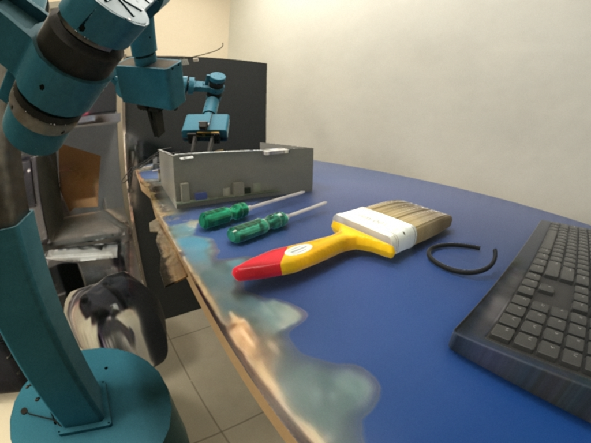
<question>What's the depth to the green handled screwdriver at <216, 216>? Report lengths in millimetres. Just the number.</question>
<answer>384</answer>
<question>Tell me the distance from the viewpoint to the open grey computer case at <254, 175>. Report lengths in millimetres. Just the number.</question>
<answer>542</answer>
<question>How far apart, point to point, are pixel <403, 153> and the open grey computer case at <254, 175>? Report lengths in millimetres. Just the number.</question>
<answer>562</answer>
